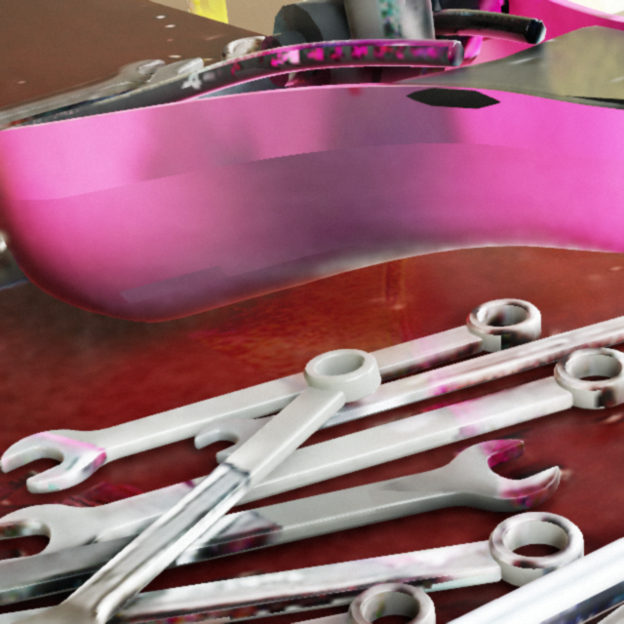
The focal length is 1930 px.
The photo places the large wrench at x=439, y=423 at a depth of 0.449 m.
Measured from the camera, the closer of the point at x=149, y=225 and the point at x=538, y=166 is the point at x=538, y=166.
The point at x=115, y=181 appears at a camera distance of 0.449 m.
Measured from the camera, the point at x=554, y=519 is 0.407 m away.
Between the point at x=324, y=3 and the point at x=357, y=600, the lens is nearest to the point at x=357, y=600.
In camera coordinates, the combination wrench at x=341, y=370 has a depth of 0.464 m.
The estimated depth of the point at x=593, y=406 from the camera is 0.455 m.
